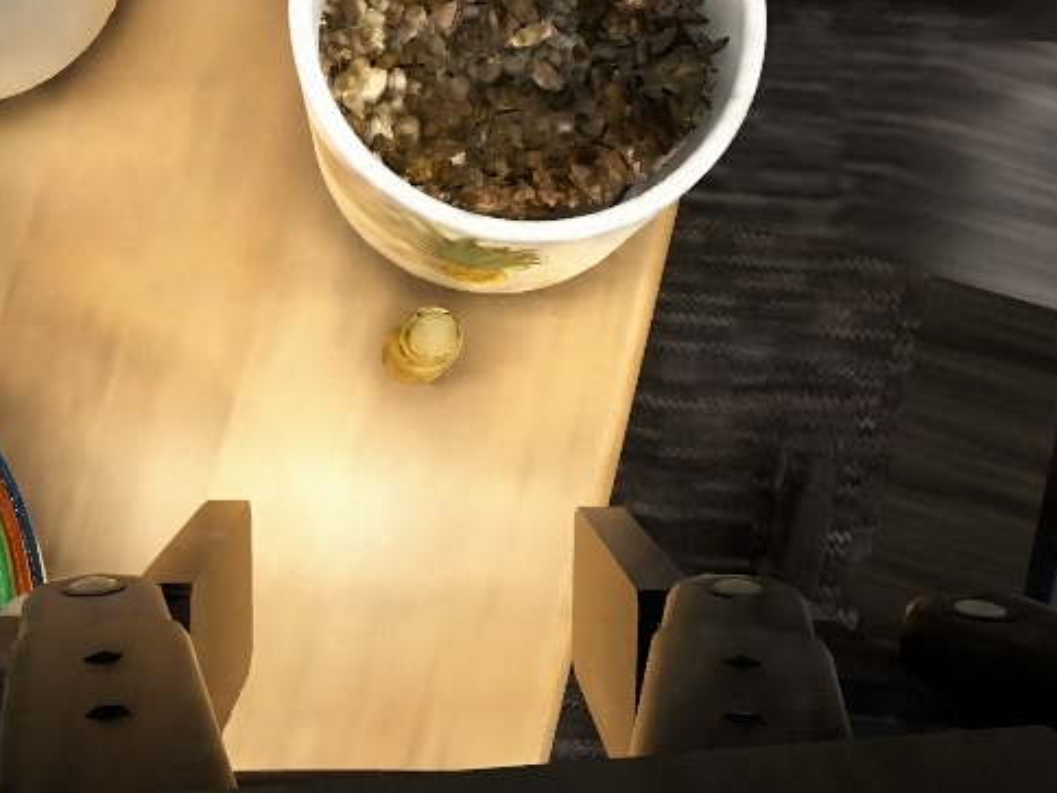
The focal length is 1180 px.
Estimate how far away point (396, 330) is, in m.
0.23
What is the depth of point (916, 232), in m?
1.29
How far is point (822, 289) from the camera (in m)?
1.27
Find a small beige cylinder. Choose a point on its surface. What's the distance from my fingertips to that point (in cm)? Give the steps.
Where the fingertips would meet: pixel (411, 584), depth: about 15.0 cm
Small beige cylinder: pixel (409, 339), depth: about 22.0 cm
Ahead = object depth - fingertip depth = 22.0 - 15.0 = 7.0 cm
Right of the fingertips: about 0.0 cm
Down from the fingertips: about -3.3 cm
Straight-line distance = sqrt(ahead^2 + right^2 + down^2) = sqrt(7.0^2 + 0.0^2 + (-3.3)^2) = 7.7 cm
